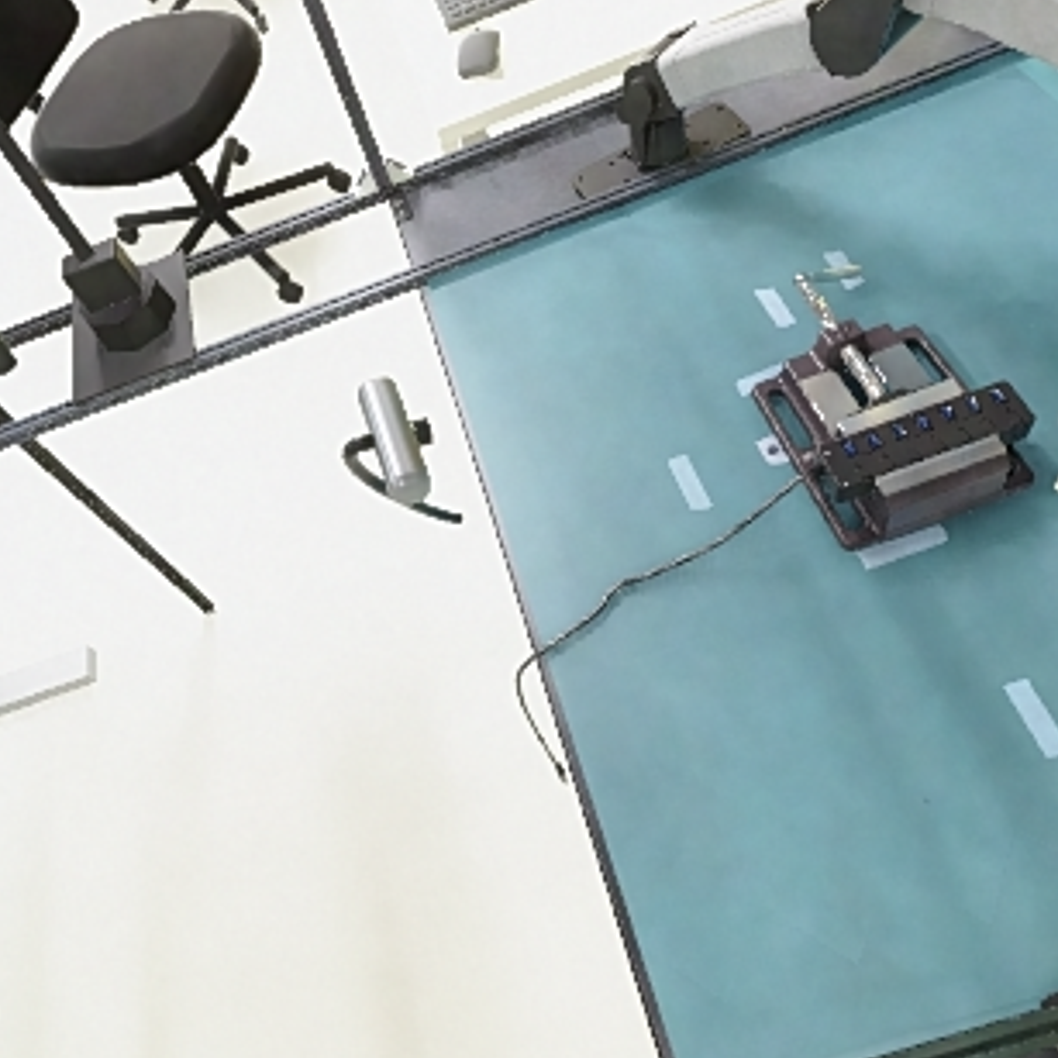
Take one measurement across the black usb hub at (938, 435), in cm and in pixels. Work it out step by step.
True span: about 17.0 cm
Edges: (820, 477), (1026, 404)
Span in the image = sqrt((1026 - 820)^2 + (477 - 404)^2) = 219 px
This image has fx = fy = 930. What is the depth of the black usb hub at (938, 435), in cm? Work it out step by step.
Depth = focal length * true span / span in the image = 930 * 17.0 / 219 = 72.2 cm
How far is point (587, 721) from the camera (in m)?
0.764
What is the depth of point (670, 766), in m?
0.729
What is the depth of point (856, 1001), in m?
0.621
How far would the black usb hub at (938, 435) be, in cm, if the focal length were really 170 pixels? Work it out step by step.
Depth = focal length * true span / span in the image = 170 * 17.0 / 219 = 13.2 cm
